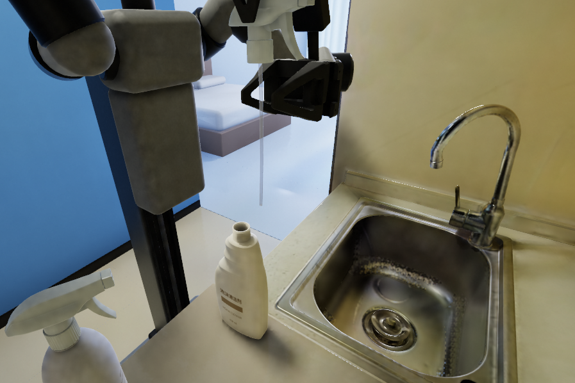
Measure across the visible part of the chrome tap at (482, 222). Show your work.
Physical size ≈ 12.3 cm
Edge pixels: (473, 246), (492, 197)
Apparent size = √((492 − 473)² + (246 − 197)²) = 53 px
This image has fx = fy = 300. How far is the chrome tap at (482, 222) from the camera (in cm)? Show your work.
Distance = focal length × physical size / apparent size = 300 × 12.3 / 53 = 69.6 cm
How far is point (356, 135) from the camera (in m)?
0.897
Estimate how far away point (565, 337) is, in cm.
48.4
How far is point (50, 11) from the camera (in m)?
0.345
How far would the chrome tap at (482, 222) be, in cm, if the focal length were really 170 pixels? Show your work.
Distance = focal length × physical size / apparent size = 170 × 12.3 / 53 = 39.5 cm
